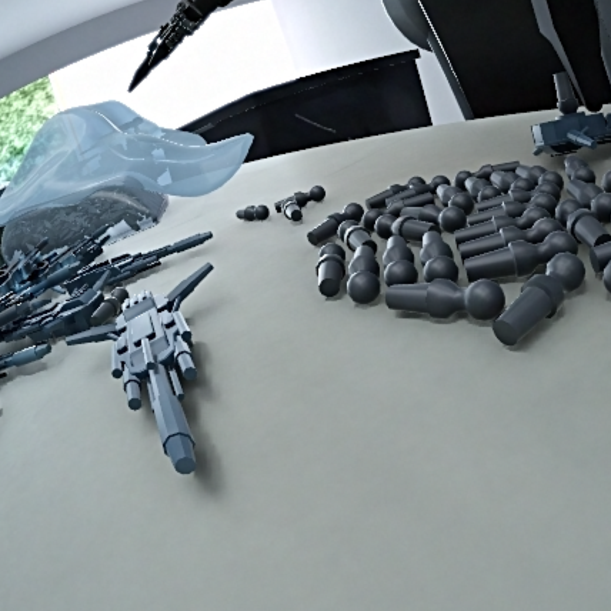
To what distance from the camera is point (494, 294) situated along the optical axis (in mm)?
69

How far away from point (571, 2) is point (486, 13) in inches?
8.73

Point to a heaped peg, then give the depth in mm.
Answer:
(478, 300), 70 mm

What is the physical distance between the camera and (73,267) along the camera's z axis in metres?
0.15

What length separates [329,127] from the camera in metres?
0.72

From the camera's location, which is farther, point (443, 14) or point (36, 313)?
point (443, 14)

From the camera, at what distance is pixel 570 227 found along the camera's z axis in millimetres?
80

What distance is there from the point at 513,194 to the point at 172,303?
9.4 centimetres

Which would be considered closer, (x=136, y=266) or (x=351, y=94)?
(x=136, y=266)

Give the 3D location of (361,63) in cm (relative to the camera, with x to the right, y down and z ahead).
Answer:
(9.5, -44.3, 74.1)

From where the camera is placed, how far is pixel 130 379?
0.275 feet

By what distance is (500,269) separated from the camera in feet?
0.26

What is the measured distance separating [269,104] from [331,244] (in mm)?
592

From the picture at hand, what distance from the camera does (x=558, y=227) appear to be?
3.17 inches

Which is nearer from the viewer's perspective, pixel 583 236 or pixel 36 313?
pixel 583 236

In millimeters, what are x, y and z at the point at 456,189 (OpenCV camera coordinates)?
(43, -34, 122)

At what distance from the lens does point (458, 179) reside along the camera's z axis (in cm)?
13.5

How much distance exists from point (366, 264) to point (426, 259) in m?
0.01
